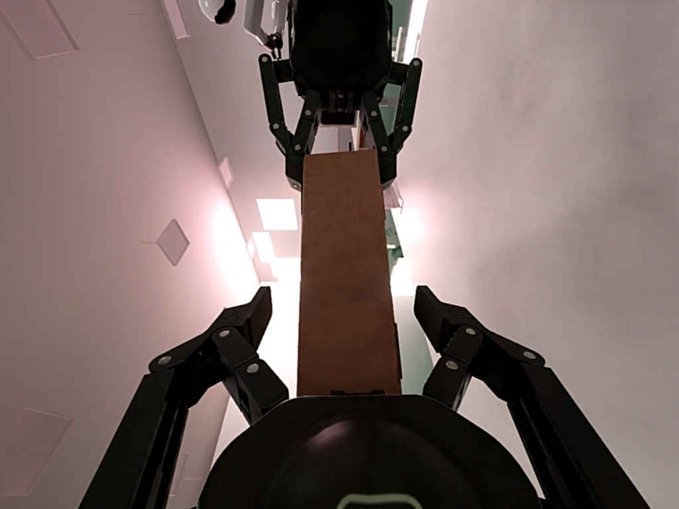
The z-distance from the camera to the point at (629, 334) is eighteen centimetres.
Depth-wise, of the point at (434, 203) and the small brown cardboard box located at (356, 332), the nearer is the small brown cardboard box located at (356, 332).
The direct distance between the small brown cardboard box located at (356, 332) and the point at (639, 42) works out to thirty centimetres.
